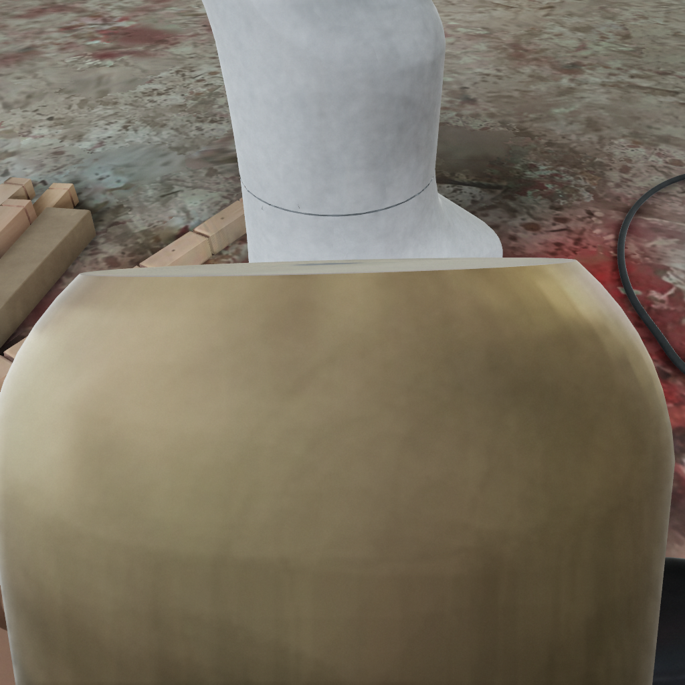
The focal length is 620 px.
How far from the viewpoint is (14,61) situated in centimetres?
96.3

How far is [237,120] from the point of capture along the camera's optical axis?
30.8 centimetres

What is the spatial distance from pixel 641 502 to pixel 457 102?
33.20 inches

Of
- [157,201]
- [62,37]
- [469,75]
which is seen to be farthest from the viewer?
[62,37]

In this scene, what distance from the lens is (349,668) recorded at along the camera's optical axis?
3.6 cm

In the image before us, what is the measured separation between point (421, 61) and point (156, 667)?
0.287 m

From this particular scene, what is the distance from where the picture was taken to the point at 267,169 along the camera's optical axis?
30.9 centimetres

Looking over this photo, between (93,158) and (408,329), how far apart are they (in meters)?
0.758

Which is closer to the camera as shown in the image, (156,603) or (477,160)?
(156,603)

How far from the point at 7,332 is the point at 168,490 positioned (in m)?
0.504

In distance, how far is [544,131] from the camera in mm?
742

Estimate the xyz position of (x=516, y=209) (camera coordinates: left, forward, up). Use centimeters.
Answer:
(-16.9, 60.9, 12.9)

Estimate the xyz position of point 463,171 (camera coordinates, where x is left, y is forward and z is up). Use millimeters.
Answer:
(-129, 670, 183)

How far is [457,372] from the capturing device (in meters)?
0.038

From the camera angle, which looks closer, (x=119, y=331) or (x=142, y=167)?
(x=119, y=331)

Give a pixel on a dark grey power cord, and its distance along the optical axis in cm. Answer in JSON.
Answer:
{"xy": [653, 326], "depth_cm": 46.8}

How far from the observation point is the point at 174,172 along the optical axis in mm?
680

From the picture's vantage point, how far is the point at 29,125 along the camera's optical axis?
78.2 cm

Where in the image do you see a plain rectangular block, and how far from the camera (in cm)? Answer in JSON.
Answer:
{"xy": [50, 249], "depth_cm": 52.5}
